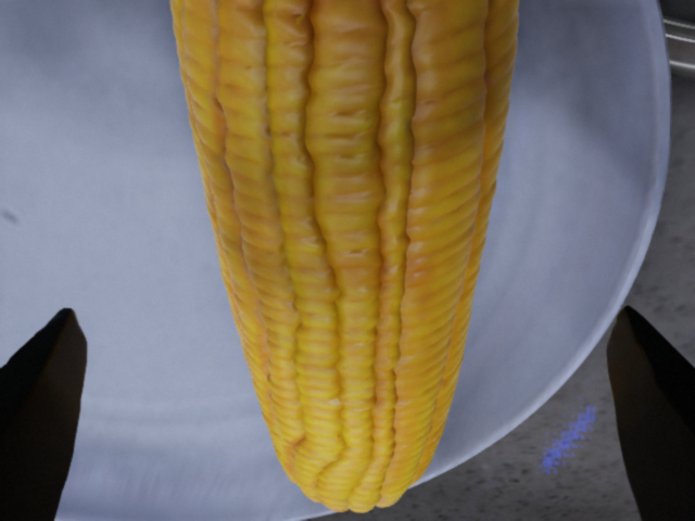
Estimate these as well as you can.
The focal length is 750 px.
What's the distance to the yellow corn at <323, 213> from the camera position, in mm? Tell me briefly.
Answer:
Approximately 107 mm.
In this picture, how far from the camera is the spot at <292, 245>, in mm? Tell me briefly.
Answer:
112 mm or so.
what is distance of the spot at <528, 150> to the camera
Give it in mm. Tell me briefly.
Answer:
156 mm, roughly.
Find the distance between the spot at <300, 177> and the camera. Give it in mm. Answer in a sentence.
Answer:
It's roughly 103 mm from the lens.
